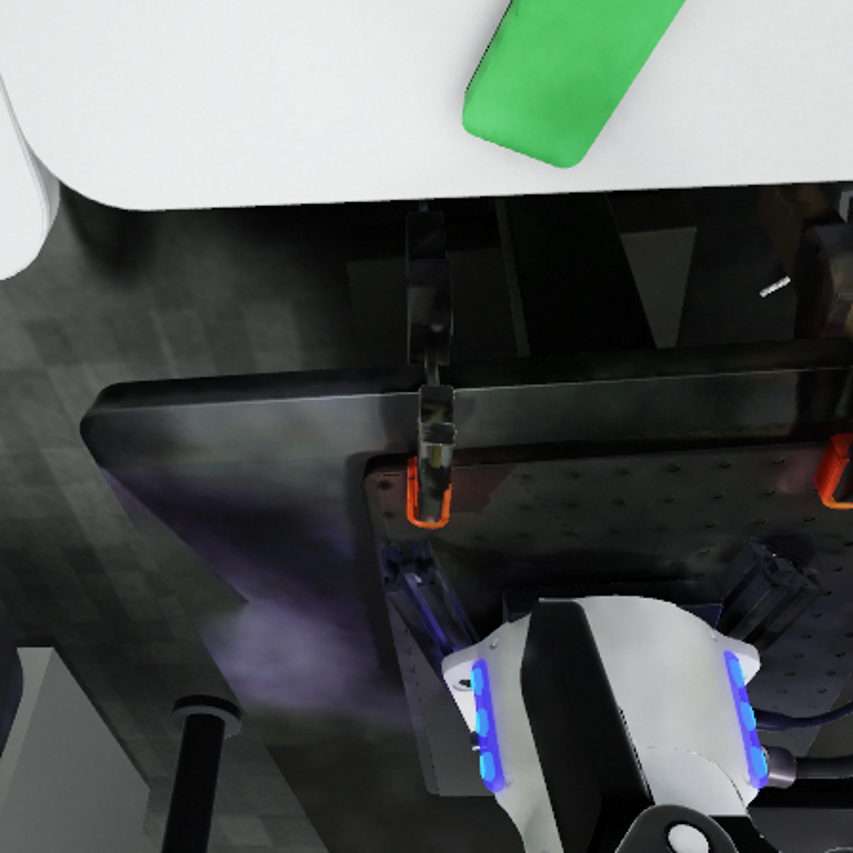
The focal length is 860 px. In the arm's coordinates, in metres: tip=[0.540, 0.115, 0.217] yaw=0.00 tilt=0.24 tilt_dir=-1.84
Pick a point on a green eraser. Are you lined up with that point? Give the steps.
Green eraser: at (583, 14)
Where the gripper would land: (342, 8)
Offset right in the image ~ 0.091 m
Offset up in the image ~ 0.007 m
Image right, in the arm's axes = (cos(yaw), sin(yaw)) = (cos(0.00), sin(0.00)) = (1.000, 0.000)
Image up, in the arm's axes = (-sin(yaw), cos(yaw)) = (0.000, 1.000)
Move = offset right * image right + offset up * image up = 0.091 * (1.000, 0.000) + 0.007 * (0.000, 1.000) = (0.091, 0.007) m
New position = tip + move = (0.540, 0.115) + (0.091, 0.007) = (0.631, 0.122) m
Distance to move = sqrt(0.091**2 + 0.007**2) = 0.091 m
Lined up (within 0.02 m)? 0.091 >= 0.02, so no
